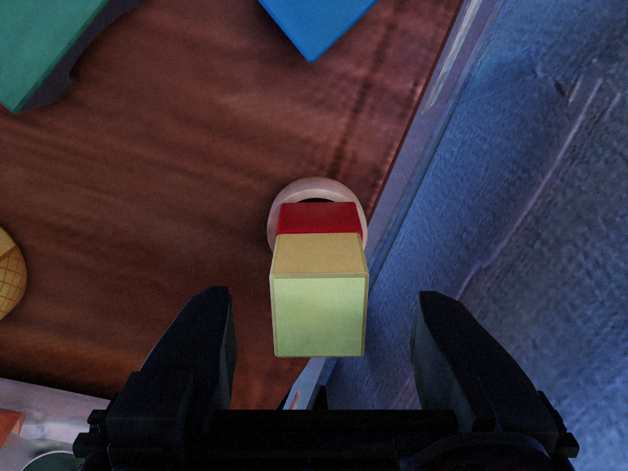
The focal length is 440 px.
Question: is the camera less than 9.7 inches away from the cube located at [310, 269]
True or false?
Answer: true

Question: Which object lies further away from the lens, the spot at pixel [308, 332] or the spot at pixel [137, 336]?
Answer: The spot at pixel [137, 336] is further.

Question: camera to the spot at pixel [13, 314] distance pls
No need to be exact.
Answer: That's 9 inches.

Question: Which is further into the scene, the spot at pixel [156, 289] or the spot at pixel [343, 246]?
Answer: The spot at pixel [156, 289] sits farther back.

